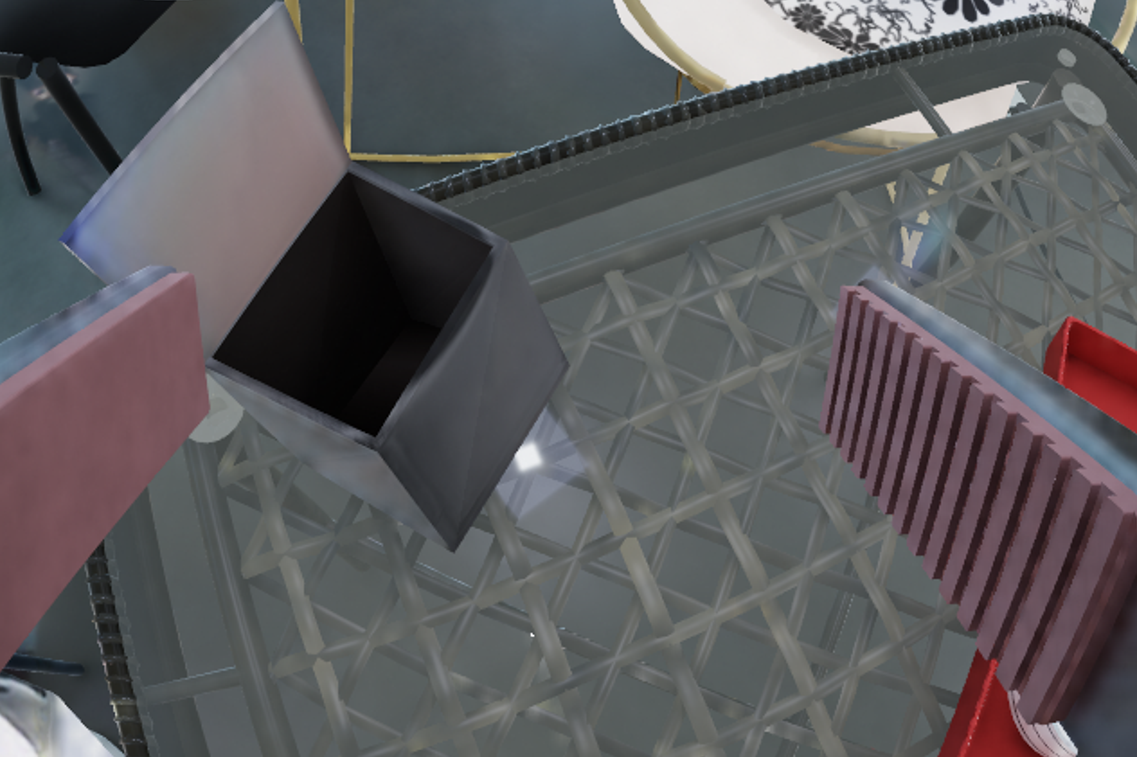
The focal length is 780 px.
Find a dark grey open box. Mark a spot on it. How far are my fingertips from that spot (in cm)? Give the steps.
Where the fingertips would meet: pixel (516, 315), depth ≈ 10.8 cm
Dark grey open box: pixel (387, 279), depth ≈ 28.3 cm
Forward = object depth - fingertip depth = 28.3 - 10.8 = 17.5 cm
Right of the fingertips ≈ -4.3 cm
Down from the fingertips ≈ -2.4 cm
Distance = √(forward² + right² + down²) = √(17.5² + (-4.3)² + (-2.4)²) = 18.2 cm
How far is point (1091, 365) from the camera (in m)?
0.278
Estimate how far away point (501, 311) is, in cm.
22.9
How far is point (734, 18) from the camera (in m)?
0.674
